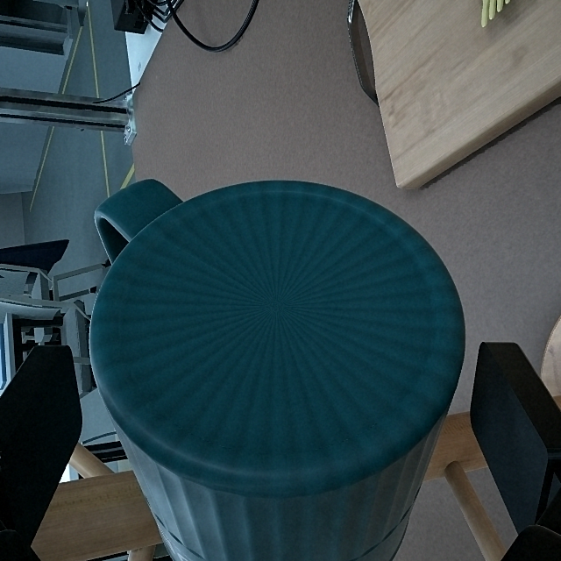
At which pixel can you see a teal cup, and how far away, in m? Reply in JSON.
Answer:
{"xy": [287, 343], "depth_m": 0.126}

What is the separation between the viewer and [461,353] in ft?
0.406

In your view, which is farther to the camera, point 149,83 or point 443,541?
point 149,83

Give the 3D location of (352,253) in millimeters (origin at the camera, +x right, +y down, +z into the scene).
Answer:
(16, -6, 139)

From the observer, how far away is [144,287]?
0.134 m

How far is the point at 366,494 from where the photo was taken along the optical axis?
0.119 m

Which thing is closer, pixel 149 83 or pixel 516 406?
pixel 516 406

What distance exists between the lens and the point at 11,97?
1.005 m

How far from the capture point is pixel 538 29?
0.337 metres

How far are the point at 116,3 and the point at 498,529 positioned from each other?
931 mm

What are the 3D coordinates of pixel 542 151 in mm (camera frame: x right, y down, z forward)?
(146, -72, 359)

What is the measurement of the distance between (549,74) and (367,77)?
0.175 metres

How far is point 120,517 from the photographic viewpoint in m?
0.198

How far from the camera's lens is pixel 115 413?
4.62 inches

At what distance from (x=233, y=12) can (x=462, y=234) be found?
1.439ft

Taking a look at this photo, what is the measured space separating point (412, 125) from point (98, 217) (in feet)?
1.000

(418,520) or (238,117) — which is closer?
(418,520)

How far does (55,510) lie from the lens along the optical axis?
0.191 meters
